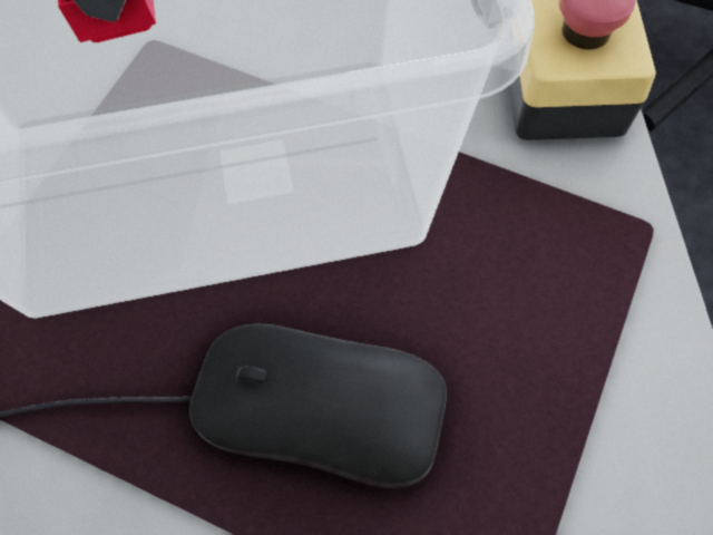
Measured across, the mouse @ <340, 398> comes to 6.4 cm.
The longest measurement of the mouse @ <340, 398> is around 12.5 cm.
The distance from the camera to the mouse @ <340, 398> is 36.1 cm.
